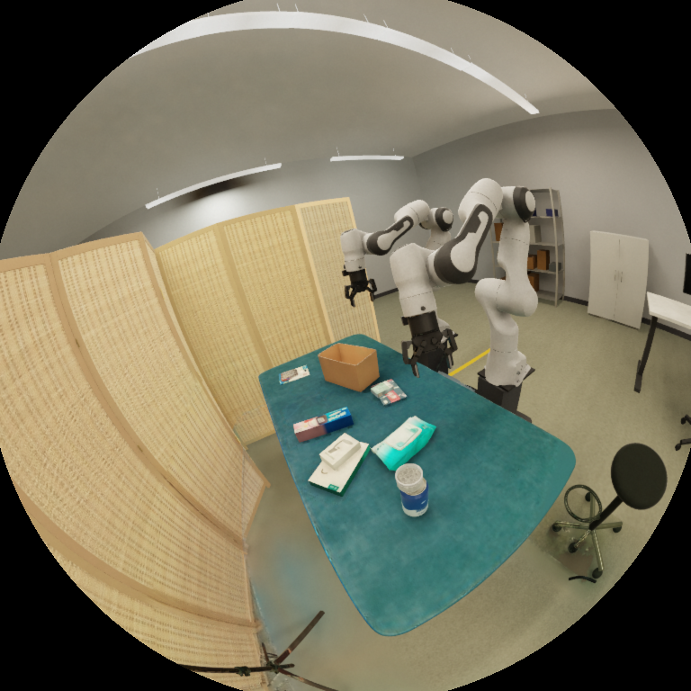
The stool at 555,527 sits 0.671 m from the camera.
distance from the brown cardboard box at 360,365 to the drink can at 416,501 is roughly 0.590 m
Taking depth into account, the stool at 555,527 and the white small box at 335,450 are 1.233 m apart.
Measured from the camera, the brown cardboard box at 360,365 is 0.969 m away.
